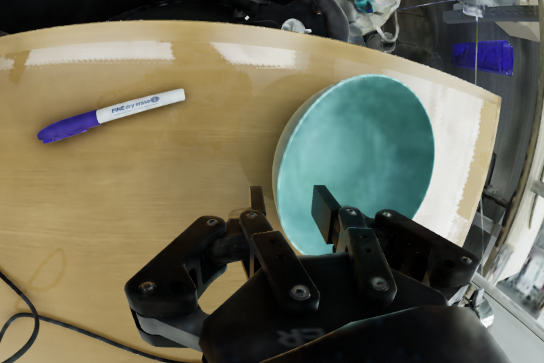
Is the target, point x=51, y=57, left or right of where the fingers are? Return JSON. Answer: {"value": "left"}
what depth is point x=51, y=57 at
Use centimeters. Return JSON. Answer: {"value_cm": 18.4}
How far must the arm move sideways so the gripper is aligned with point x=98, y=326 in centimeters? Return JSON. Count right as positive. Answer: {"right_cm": -21.7}
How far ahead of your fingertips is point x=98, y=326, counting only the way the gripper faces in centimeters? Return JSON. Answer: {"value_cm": 4.4}
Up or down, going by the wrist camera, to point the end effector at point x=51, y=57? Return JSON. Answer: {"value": "up"}
